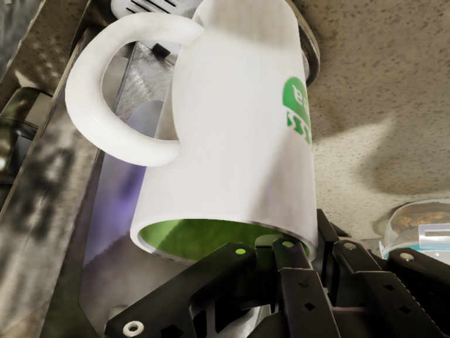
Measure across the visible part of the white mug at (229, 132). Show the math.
Physical span ≈ 9.4 cm
Edge pixels: (92, 143), (310, 127)
Span in the image = √((310 - 92)² + (143 - 127)²) = 219 px
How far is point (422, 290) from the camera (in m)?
0.12
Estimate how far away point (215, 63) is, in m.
0.15
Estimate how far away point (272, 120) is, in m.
0.14
